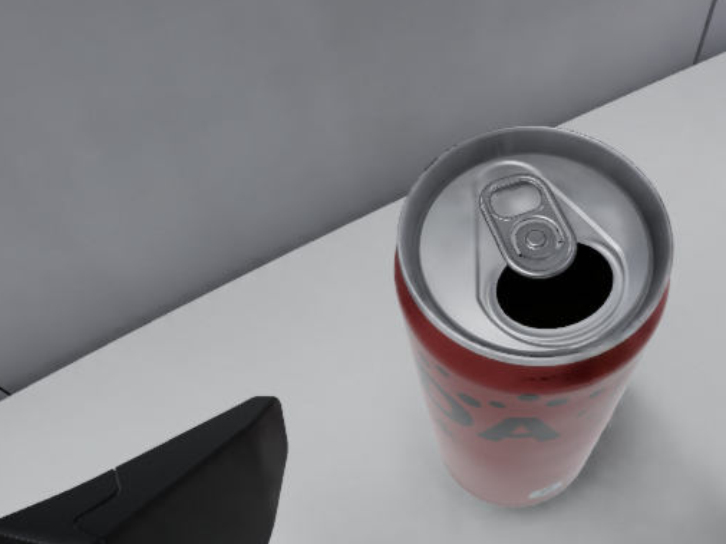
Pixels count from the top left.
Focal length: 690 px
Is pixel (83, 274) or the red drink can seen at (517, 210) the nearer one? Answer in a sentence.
In the depth comparison of pixel (83, 274) and the red drink can seen at (517, 210), the closer one is the red drink can seen at (517, 210).
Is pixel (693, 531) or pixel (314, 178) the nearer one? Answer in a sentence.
In the depth comparison of pixel (693, 531) and pixel (314, 178), the closer one is pixel (693, 531).
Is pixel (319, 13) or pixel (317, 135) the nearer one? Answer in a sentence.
In the depth comparison of pixel (319, 13) and pixel (317, 135), the closer one is pixel (319, 13).
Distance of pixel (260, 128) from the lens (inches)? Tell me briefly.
The camera sees pixel (260, 128) at a depth of 10.0 inches.
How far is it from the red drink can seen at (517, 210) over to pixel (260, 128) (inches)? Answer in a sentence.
The 3D distance between the red drink can seen at (517, 210) and pixel (260, 128) comes to 5.6 inches.
